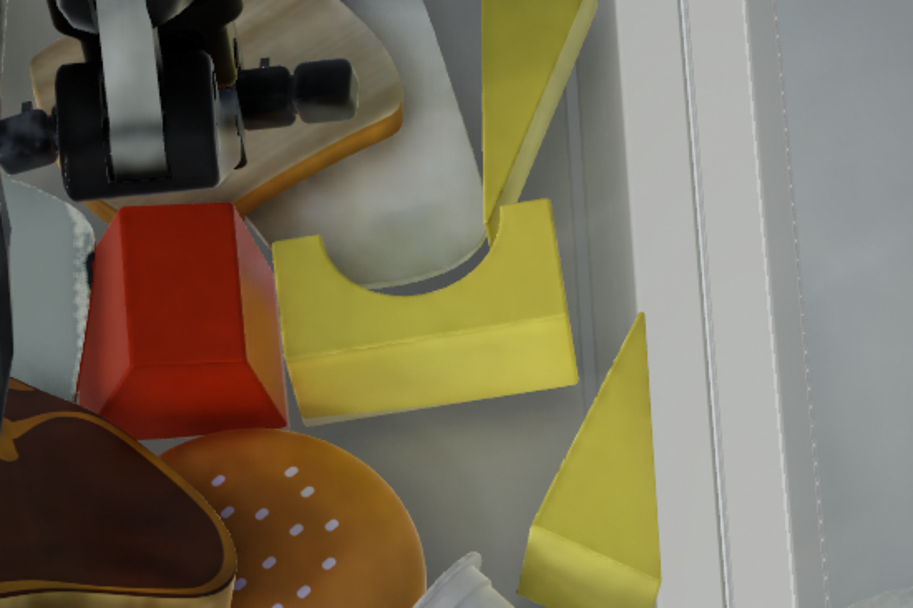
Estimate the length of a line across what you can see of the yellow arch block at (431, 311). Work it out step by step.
Physical size ≈ 5.7 cm
Endpoints: (282, 335), (564, 290)
Size in pixels = sqrt((564 - 282)^2 + (335 - 290)^2) = 286 px
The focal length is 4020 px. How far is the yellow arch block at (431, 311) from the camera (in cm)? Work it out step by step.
Distance = focal length * physical size / size in pixels = 4020 * 5.7 / 286 = 80.1 cm
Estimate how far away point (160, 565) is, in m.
0.767
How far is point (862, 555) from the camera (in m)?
0.815
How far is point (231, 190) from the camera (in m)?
0.840
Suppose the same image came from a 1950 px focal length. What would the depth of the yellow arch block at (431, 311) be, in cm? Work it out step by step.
Distance = focal length * physical size / size in pixels = 1950 * 5.7 / 286 = 38.9 cm
